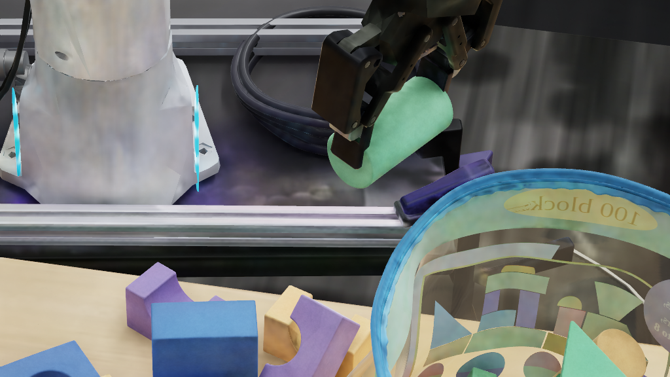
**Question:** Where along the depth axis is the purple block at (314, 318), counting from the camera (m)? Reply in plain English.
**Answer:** Roughly 1.56 meters.

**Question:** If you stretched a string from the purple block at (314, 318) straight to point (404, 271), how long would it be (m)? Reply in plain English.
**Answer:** About 0.27 meters apart.

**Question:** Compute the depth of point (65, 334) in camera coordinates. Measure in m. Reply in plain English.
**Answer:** Close to 1.64 meters.

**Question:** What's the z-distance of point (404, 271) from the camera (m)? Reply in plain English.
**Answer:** It's roughly 1.30 meters from the lens.

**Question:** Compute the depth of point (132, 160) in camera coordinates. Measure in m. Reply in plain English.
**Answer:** It's about 1.78 meters away.

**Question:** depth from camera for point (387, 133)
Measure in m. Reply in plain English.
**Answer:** I'd estimate 1.29 meters.

